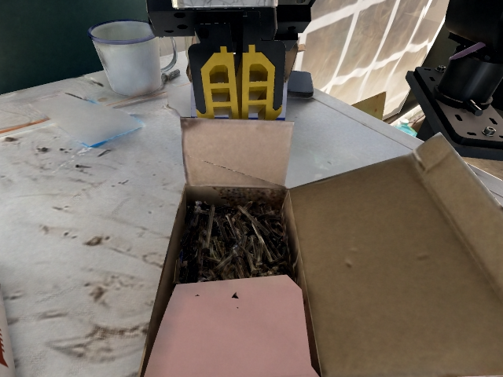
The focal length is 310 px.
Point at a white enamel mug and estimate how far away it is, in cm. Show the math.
Pixel: (115, 49)
Endpoints: (123, 19), (155, 90)
Span in pixels = sqrt((155 - 123)**2 + (90 - 19)**2) = 78 px
Actual span ~ 10.5 cm
Distance from the camera = focal length * actual span / span in pixels = 310 * 10.5 / 78 = 41.7 cm
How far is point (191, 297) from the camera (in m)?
0.162
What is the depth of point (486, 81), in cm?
36.7
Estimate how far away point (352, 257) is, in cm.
16.8
